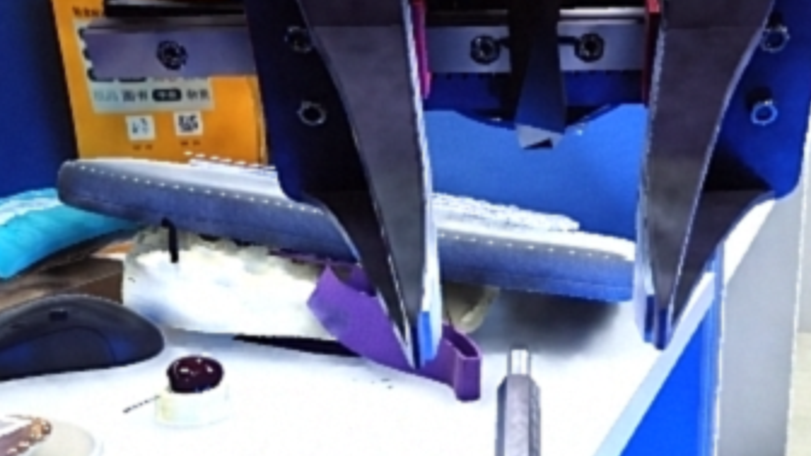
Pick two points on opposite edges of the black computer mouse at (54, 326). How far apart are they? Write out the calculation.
True size ≈ 4.9 cm
Opposite edges: (51, 296), (61, 373)
Size in pixels = √((61 − 51)² + (373 − 296)²) = 78 px
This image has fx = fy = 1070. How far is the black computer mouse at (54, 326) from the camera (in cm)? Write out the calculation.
Depth = focal length × true size / size in pixels = 1070 × 4.9 / 78 = 67.2 cm
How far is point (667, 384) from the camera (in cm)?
98.7
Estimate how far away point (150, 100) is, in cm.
95.2
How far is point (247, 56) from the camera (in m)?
0.203
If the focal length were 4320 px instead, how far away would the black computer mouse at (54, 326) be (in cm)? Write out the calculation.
Depth = focal length × true size / size in pixels = 4320 × 4.9 / 78 = 271.4 cm
